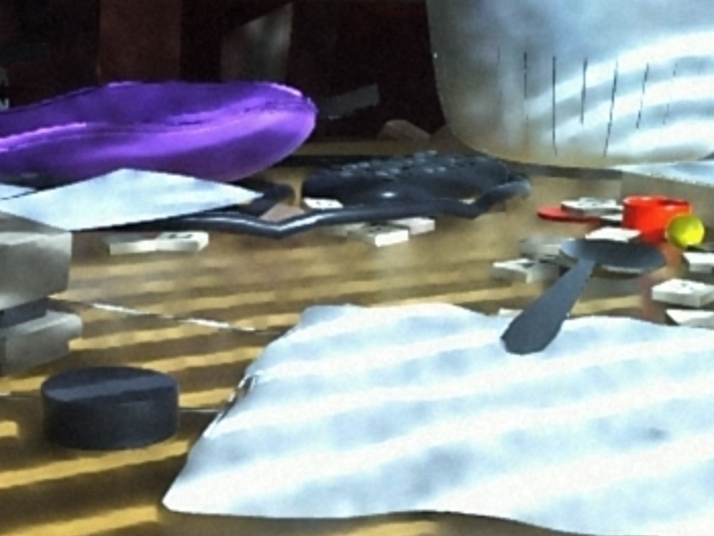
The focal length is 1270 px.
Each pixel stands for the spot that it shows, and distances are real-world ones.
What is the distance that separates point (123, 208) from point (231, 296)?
0.278 ft

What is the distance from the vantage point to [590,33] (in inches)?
28.30

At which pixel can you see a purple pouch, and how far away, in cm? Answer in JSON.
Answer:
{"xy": [31, 141], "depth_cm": 59.4}

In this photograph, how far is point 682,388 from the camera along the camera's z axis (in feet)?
1.01

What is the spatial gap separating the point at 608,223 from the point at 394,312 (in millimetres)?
263

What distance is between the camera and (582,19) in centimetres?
71.7

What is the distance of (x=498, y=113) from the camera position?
0.76m

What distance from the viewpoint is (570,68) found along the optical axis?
72.8 cm

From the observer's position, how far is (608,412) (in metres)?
0.29

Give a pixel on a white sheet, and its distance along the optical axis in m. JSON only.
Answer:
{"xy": [647, 408], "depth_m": 0.291}

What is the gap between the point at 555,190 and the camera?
29.00 inches

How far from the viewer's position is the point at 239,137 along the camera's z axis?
2.002 ft

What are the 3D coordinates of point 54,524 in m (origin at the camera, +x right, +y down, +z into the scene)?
(-0.057, 0.048, 0.238)

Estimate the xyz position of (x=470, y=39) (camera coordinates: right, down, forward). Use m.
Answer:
(0.067, -0.134, 0.760)
